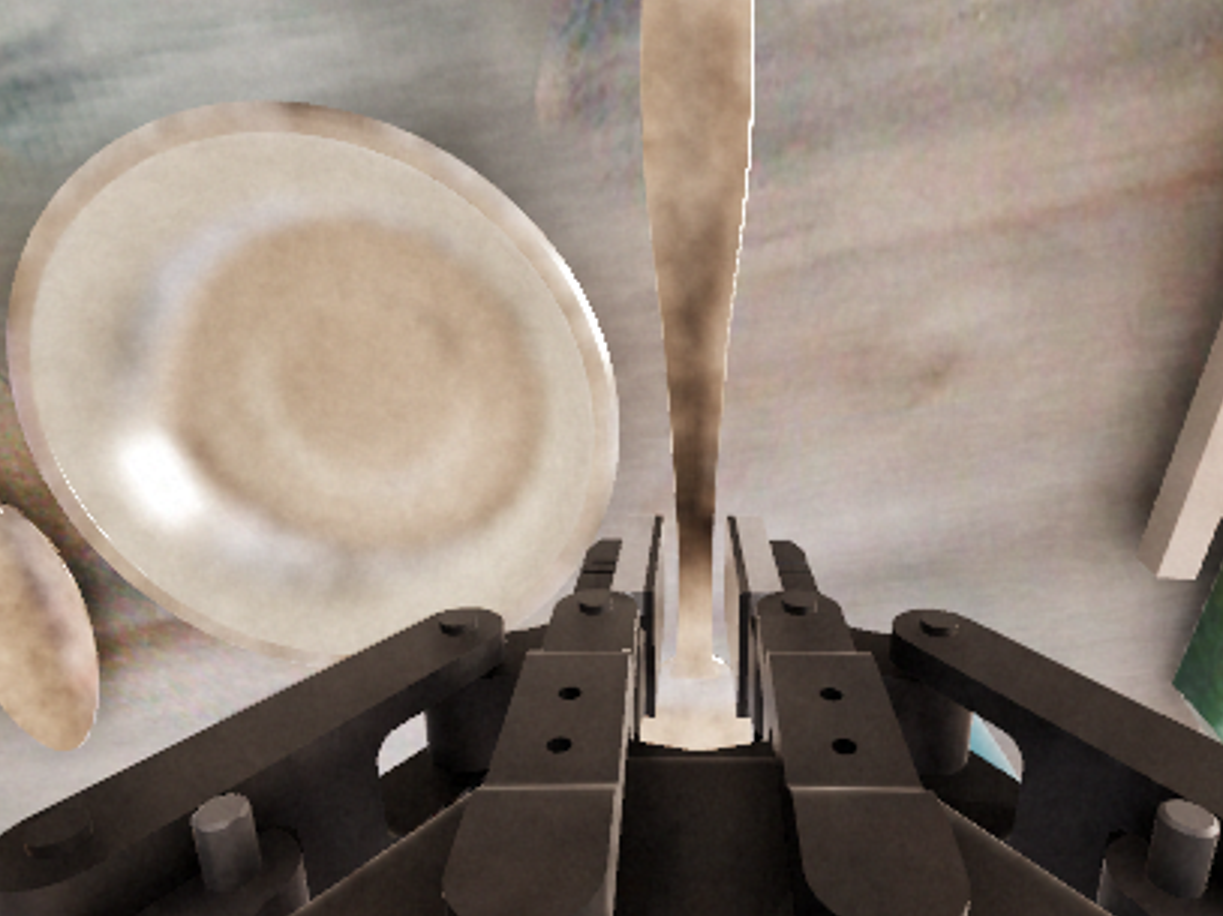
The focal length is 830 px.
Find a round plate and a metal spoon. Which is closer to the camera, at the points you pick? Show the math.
Round plate: pixel (256, 373), depth ≈ 23.0 cm
Metal spoon: pixel (7, 596), depth ≈ 25.6 cm
Compare the depths: 23.0 < 25.6
Closer: round plate
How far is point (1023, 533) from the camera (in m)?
0.259
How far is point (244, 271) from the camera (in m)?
0.220
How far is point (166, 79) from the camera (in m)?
0.202
